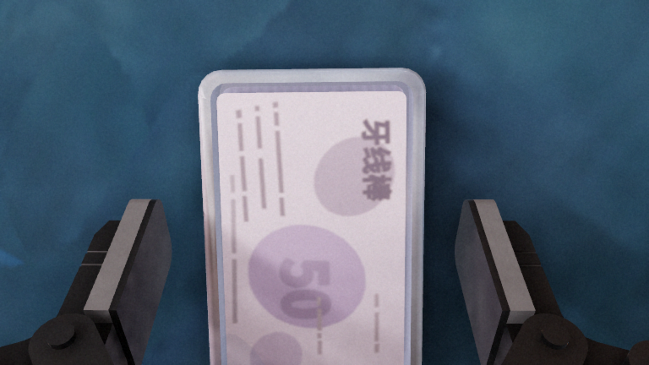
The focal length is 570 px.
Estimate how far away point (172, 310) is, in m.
0.178
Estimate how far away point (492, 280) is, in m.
0.121
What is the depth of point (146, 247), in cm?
13.3
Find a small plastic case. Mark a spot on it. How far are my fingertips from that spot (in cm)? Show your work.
Where the fingertips would meet: at (313, 217), depth ≈ 15.2 cm
Small plastic case: at (313, 219), depth ≈ 14.8 cm
Forward = object depth - fingertip depth = 14.8 - 15.2 = -0.4 cm
Right of the fingertips ≈ 0.0 cm
Down from the fingertips ≈ 0.0 cm
Total distance = √(forward² + right² + down²) = √((-0.4)² + 0.0² + 0.0²) = 0.4 cm
